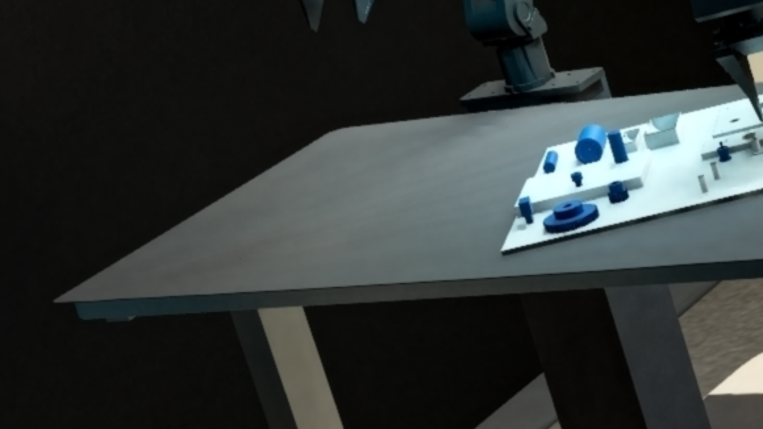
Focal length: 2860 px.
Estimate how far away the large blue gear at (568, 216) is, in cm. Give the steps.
Real span ≈ 6.2 cm
Edges: (543, 225), (597, 207)
Span in pixels = √((597 - 543)² + (225 - 207)²) = 57 px
Depth = focal length · real span / span in pixels = 2860 · 6.2 / 57 = 311.1 cm
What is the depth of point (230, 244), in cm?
355.3
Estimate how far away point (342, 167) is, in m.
3.751
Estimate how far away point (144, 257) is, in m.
3.622
